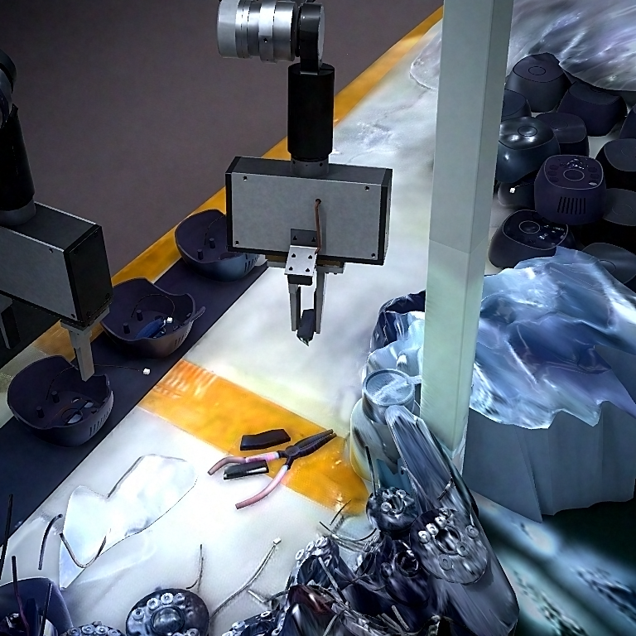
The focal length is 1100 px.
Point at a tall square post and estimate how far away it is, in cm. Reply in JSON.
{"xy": [472, 21], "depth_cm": 70.9}
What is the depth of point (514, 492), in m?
1.009
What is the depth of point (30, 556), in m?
0.994
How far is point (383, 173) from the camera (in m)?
1.037
